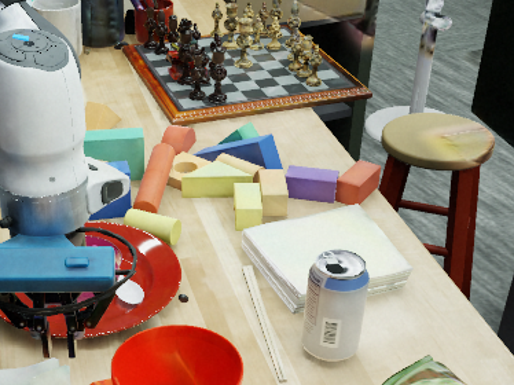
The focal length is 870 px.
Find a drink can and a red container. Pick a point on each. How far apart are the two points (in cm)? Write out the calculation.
Drink can: at (327, 314), depth ≈ 96.0 cm
Red container: at (205, 378), depth ≈ 94.3 cm
Gap in the image plane ≈ 15.3 cm
Depth gap = 96.0 - 94.3 = 1.7 cm
Distance = sqrt(gap in the image plane^2 + depth gap^2) = sqrt(15.3^2 + 1.7^2) = 15.4 cm
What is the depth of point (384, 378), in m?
0.979
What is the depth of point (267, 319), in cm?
106.5
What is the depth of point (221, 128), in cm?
151.4
